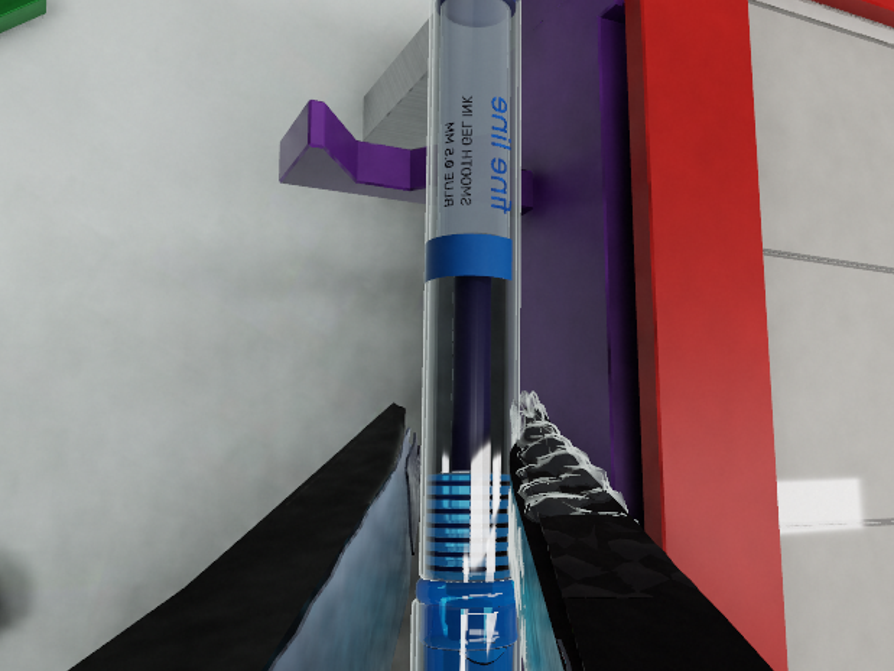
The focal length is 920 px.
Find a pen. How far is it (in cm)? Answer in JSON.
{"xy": [455, 237], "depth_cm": 10.2}
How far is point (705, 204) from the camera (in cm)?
11.6
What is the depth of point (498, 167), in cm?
10.4
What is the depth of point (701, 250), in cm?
11.4
